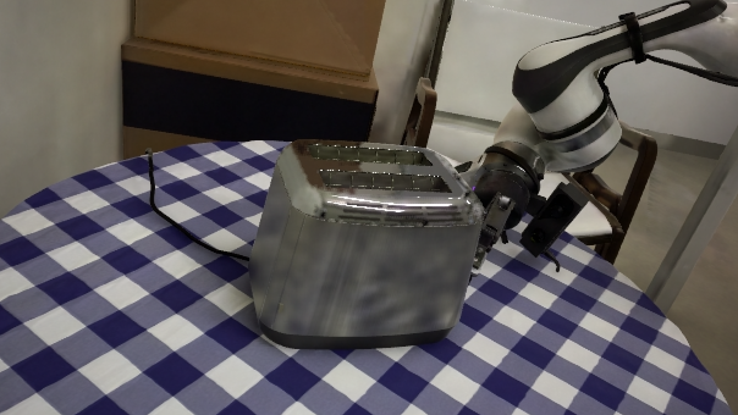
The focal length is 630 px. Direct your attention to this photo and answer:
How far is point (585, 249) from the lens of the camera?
1008 mm

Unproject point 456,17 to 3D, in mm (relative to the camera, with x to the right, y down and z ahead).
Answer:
(234, -508, 1703)

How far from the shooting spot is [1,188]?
0.910 metres

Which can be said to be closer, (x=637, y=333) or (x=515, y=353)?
(x=515, y=353)

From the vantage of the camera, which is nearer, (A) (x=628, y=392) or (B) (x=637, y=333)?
(A) (x=628, y=392)

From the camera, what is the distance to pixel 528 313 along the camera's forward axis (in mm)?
825

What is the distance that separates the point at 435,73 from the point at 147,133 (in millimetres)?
769

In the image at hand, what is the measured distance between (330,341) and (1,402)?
0.310 m

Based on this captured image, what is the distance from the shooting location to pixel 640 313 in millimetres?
882

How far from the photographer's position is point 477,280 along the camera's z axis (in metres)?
0.866

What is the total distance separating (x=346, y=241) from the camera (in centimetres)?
61.0

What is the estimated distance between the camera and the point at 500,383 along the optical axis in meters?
0.697

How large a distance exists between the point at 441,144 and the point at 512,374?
1.180m

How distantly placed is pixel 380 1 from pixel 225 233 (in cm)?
75.7

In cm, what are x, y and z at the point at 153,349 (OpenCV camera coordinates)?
(-21.8, 14.4, 62.9)

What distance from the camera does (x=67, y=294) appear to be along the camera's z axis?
26.41 inches

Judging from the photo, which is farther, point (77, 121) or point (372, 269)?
point (77, 121)

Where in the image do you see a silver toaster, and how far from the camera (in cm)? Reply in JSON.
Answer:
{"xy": [331, 285], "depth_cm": 63.4}
